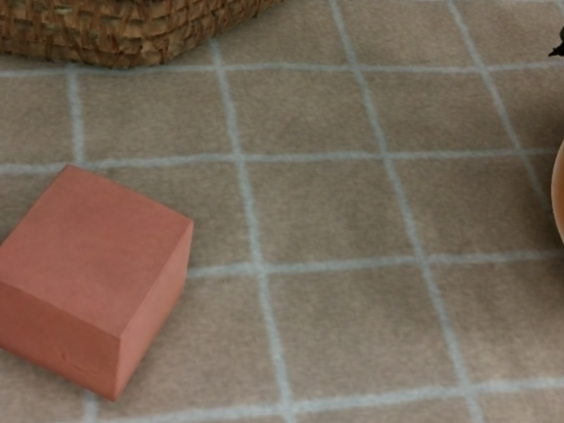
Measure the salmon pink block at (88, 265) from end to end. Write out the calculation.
Actual size: about 4.7 cm
Edge pixels: (39, 366), (127, 188)
Size in pixels = sqrt((127 - 39)^2 + (366 - 188)^2) = 199 px
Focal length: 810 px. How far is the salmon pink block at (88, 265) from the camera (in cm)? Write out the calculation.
Distance = focal length * actual size / size in pixels = 810 * 4.7 / 199 = 19.1 cm
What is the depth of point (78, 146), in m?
0.240
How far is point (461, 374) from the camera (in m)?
0.209
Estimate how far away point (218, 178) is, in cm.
23.8
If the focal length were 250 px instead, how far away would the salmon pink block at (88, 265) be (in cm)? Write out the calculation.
Distance = focal length * actual size / size in pixels = 250 * 4.7 / 199 = 5.9 cm
